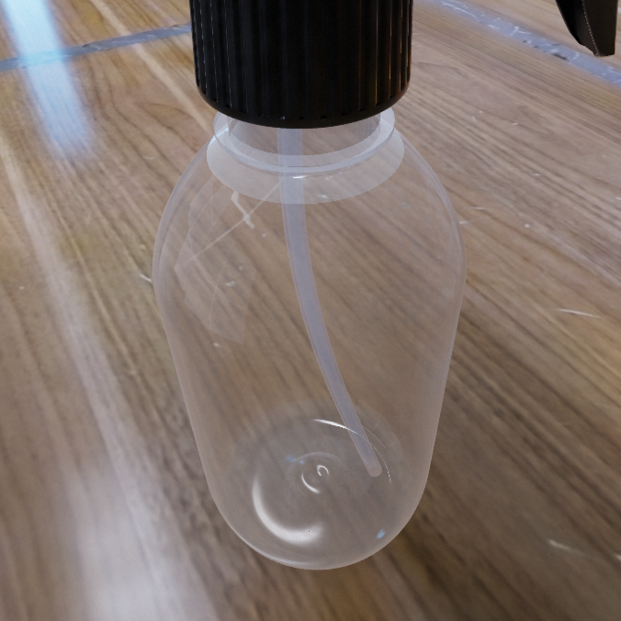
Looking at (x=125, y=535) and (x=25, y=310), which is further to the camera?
(x=25, y=310)

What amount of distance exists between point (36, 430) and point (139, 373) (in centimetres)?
3.8

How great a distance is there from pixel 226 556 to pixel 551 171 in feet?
0.800

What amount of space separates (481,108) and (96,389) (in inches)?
10.63

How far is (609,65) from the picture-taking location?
0.392 metres

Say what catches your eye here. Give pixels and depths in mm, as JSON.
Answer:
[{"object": "spray bottle", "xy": [289, 402], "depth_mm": 101}]

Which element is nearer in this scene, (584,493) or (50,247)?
(584,493)

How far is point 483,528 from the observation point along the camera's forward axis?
0.564 ft

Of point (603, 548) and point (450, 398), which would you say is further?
point (450, 398)

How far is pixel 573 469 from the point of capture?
0.605 ft

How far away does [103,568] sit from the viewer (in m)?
0.167

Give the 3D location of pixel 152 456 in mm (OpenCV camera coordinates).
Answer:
(-50, 47, 192)

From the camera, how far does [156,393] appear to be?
20.9 centimetres

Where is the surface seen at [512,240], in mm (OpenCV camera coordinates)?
(89, -31, 266)

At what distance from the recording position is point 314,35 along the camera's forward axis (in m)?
0.073

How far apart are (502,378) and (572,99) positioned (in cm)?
23.0

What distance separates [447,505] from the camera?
0.177 meters

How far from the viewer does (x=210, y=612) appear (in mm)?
158
